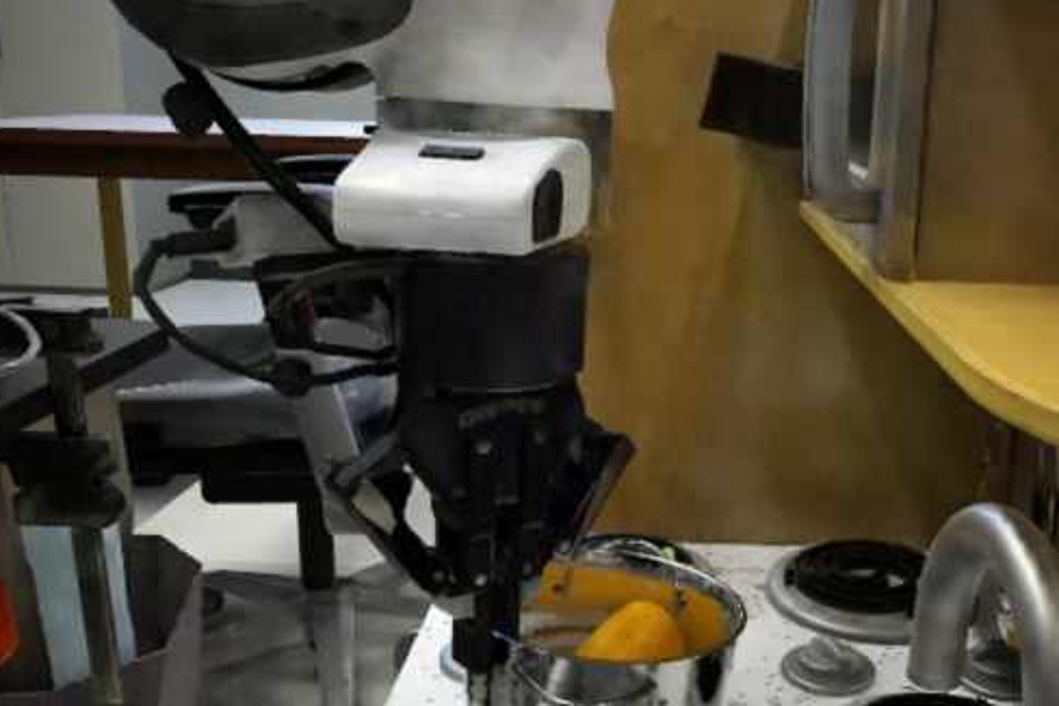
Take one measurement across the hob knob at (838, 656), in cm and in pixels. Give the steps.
Actual size ≈ 3.5 cm
Opposite edges: (799, 656), (861, 656)
Size in pixels = 861 − 799 = 62 px
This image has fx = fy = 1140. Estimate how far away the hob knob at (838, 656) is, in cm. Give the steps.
Distance from the camera = focal length × actual size ÷ size in pixels = 1140 × 3.5 ÷ 62 = 64.4 cm
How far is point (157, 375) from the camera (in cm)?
155.7
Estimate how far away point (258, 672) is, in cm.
173.7
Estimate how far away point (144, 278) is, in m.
0.420
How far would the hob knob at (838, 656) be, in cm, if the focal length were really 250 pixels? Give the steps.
Distance from the camera = focal length × actual size ÷ size in pixels = 250 × 3.5 ÷ 62 = 14.1 cm
